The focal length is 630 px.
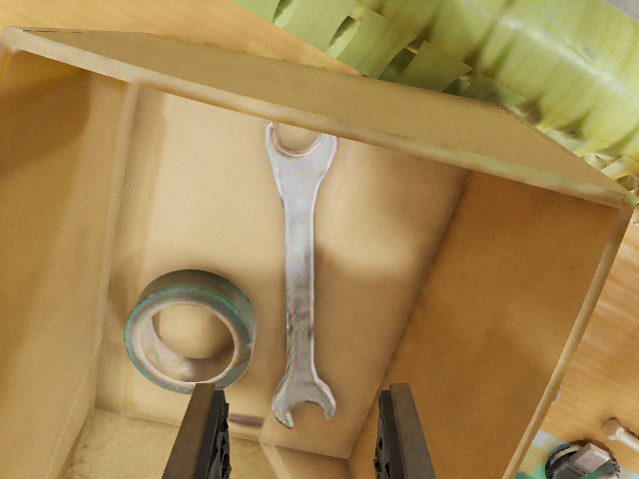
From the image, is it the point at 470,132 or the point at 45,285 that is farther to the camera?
the point at 45,285

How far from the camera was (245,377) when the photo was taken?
27.7 cm

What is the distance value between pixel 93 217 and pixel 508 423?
15.0 cm

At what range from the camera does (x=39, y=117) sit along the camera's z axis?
152mm

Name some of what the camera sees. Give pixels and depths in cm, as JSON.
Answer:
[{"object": "bolt", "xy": [616, 429], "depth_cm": 30.4}, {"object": "open end wrench", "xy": [296, 185], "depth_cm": 23.3}, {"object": "tape roll", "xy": [138, 343], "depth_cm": 25.0}]

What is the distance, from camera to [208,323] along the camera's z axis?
26.5cm

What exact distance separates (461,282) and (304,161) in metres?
0.07

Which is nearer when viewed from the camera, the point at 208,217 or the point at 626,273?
the point at 208,217

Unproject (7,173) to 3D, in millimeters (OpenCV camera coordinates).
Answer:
(-73, -16, 148)

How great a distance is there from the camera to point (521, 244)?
0.19 meters

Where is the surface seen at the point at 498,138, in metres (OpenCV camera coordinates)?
(0.047, -0.026, 0.164)

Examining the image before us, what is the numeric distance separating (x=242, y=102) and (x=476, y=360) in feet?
0.39

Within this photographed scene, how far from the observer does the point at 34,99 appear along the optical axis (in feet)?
0.48

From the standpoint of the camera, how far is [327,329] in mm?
266

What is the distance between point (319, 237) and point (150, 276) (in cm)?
7.1

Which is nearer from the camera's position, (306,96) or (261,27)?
(306,96)

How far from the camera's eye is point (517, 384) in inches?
6.95

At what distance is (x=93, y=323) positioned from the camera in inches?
9.89
